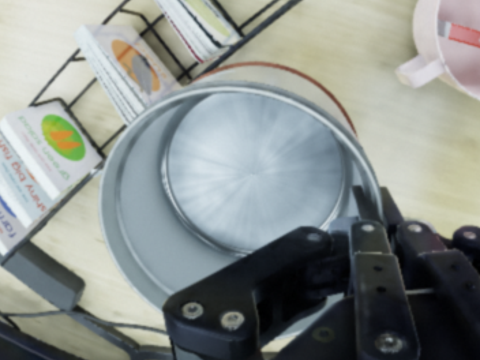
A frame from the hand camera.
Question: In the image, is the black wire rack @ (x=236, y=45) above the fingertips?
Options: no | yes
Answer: yes

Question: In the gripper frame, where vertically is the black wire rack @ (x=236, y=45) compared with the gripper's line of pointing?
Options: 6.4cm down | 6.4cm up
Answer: 6.4cm up

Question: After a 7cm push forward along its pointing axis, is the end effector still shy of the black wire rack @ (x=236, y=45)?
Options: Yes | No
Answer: Yes

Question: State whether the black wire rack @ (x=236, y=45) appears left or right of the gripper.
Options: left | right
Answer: left

